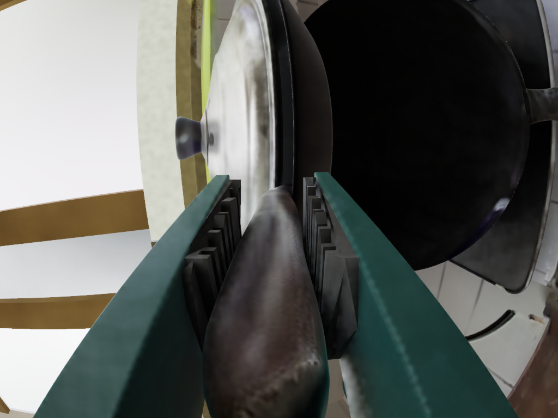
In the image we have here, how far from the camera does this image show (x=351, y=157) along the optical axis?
335 millimetres

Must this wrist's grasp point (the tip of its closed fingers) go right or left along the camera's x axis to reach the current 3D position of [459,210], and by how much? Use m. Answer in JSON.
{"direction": "right", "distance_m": 0.166}

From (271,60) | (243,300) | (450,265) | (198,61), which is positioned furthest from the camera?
(198,61)

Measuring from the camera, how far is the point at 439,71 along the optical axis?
0.23 m

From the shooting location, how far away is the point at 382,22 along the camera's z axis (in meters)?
0.23

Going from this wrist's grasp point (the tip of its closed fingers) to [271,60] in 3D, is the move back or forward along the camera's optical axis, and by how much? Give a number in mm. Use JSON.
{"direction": "forward", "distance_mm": 42}

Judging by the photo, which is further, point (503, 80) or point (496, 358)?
point (496, 358)

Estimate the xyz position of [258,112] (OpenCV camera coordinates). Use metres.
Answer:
(-0.012, -0.053, 0.144)

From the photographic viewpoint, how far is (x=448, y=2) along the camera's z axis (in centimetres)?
14.9

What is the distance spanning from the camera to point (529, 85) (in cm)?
14.4

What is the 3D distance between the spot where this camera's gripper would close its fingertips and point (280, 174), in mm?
58

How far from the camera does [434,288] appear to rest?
39.6 centimetres

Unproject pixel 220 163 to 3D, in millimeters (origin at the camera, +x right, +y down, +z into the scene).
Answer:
(-42, -33, 193)

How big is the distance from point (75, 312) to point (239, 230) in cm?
67.3

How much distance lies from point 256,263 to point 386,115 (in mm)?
309

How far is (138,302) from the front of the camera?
0.03 m

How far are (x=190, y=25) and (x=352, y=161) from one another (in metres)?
0.39

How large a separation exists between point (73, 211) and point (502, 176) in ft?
2.17

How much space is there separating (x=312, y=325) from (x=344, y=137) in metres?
0.33

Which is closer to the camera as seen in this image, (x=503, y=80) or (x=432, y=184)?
(x=503, y=80)

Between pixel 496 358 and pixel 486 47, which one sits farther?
pixel 496 358

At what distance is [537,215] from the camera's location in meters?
0.16

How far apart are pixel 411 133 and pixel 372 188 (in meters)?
0.08

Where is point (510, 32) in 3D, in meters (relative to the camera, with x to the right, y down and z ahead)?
(0.204, -0.155, 0.144)

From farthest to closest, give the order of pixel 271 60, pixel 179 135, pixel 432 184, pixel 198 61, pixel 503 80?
pixel 198 61
pixel 432 184
pixel 179 135
pixel 503 80
pixel 271 60

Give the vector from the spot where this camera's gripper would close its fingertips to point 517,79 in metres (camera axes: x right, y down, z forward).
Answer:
(0.167, -0.091, 0.043)

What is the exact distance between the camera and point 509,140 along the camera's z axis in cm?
15.5
